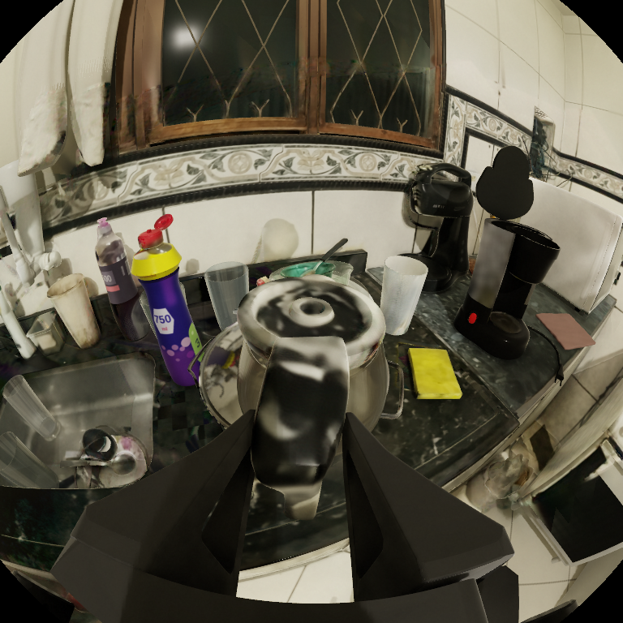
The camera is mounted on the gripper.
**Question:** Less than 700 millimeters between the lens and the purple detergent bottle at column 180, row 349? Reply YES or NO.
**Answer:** YES.

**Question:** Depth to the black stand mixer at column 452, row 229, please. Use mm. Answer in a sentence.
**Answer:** Along the camera's viewing axis, the black stand mixer at column 452, row 229 is 706 millimeters out.

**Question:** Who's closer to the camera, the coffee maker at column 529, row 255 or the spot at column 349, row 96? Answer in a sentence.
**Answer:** Between the coffee maker at column 529, row 255 and the spot at column 349, row 96, the one closer to the camera is the coffee maker at column 529, row 255.

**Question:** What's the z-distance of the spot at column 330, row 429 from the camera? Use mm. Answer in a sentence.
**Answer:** The depth at the spot at column 330, row 429 is 91 millimeters.

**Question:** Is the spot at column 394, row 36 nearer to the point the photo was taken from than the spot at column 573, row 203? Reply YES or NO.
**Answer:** YES.

